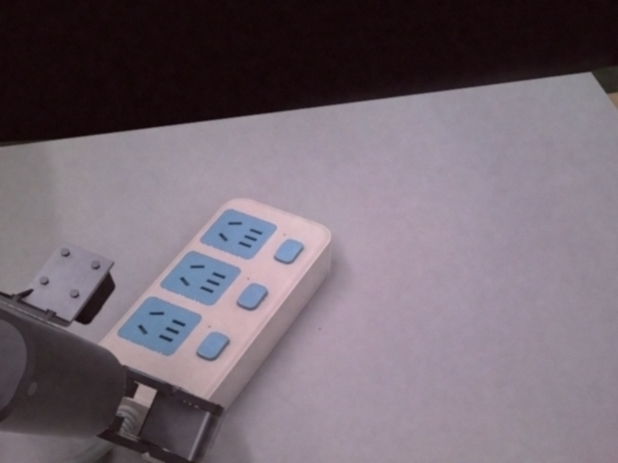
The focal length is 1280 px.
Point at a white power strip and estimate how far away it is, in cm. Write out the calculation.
Pixel: (249, 278)
Edges: (174, 259), (281, 339)
Size in the image = √((281 - 174)² + (339 - 259)²) = 134 px
Real size ≈ 7.4 cm
Distance from the camera = focal length · real size / size in the image = 1280 · 7.4 / 134 = 70.7 cm
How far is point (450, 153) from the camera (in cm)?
83.1
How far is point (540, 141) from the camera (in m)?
0.843
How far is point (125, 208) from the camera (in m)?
0.785
